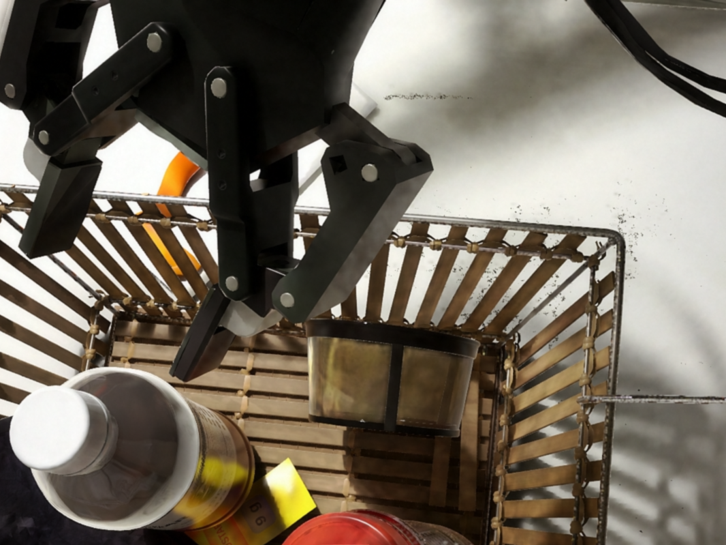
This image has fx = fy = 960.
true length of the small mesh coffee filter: 7.9 cm
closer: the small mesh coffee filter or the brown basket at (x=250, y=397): the small mesh coffee filter
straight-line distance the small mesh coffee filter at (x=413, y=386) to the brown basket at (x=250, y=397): 12.7 cm
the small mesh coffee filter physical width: 5.0 cm
